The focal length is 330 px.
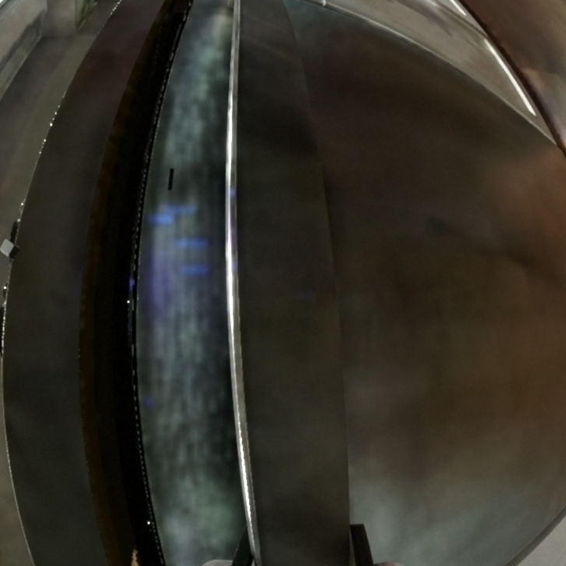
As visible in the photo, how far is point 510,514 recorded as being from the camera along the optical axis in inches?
7.01

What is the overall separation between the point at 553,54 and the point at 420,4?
17.79 inches

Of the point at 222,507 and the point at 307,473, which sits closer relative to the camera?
the point at 307,473

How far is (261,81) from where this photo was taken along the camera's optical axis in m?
0.138

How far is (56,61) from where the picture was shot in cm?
82.5

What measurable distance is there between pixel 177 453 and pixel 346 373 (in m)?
0.095

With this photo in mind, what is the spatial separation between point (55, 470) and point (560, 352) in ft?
1.399

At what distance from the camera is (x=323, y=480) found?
0.326 feet

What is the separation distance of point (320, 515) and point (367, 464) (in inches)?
2.74

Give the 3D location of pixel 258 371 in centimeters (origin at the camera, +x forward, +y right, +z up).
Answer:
(10.0, -0.8, -2.7)

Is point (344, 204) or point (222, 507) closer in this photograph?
point (222, 507)

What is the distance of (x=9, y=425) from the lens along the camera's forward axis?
97 millimetres

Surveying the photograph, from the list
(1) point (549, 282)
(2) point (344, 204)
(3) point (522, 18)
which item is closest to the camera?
(2) point (344, 204)

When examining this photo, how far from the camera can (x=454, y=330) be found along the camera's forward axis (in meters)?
0.206

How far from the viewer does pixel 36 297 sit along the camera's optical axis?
0.387 feet

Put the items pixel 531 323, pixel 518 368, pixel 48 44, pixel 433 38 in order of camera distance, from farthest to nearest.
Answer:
pixel 48 44, pixel 433 38, pixel 531 323, pixel 518 368

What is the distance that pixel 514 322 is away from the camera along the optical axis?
23.8cm

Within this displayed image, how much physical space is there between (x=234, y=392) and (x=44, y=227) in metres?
0.118

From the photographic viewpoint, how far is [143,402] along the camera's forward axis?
130mm

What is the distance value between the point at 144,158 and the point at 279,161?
113 mm

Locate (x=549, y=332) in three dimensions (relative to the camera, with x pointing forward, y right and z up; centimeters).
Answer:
(26.0, 27.3, -4.7)

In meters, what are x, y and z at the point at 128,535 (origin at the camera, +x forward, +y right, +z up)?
(0.225, -0.154, -0.232)
